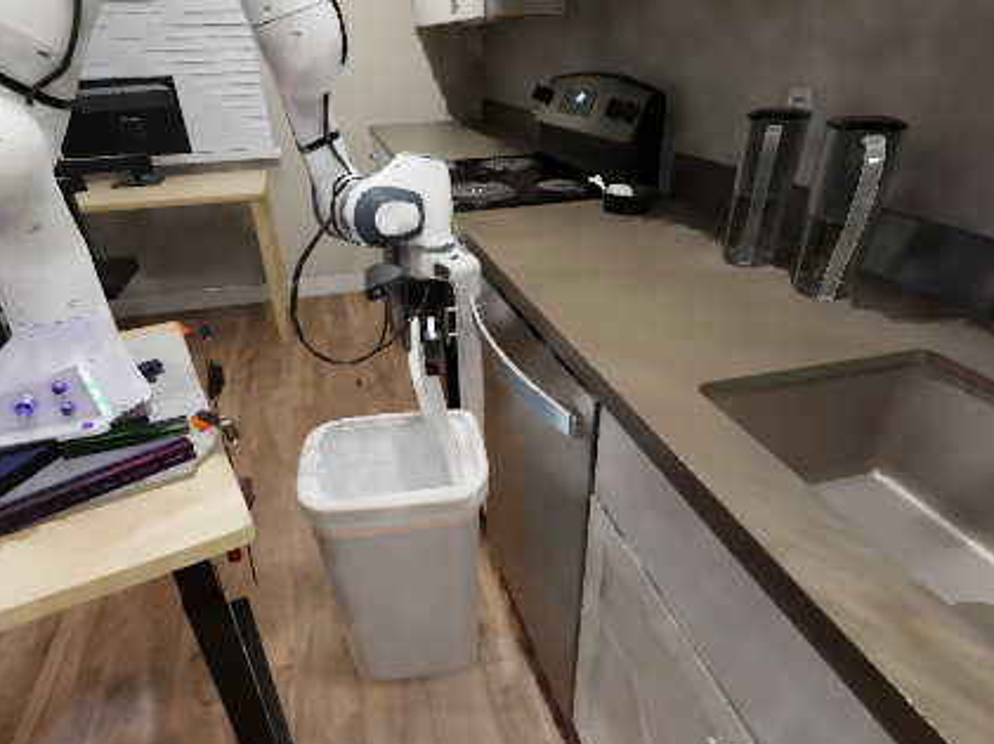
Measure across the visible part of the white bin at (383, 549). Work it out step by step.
Physical span: about 35.8 cm
Edges: (314, 537), (488, 476)
Span in the image = sqrt((488 - 314)^2 + (537 - 476)^2) = 184 px
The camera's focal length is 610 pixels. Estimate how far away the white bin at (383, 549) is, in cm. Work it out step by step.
Depth = focal length * physical span / span in the image = 610 * 35.8 / 184 = 118.7 cm
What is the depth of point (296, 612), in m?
1.645
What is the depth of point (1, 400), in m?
0.756
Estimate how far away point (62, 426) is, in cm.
79.2
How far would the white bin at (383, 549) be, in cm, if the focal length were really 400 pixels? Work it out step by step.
Depth = focal length * physical span / span in the image = 400 * 35.8 / 184 = 77.8 cm
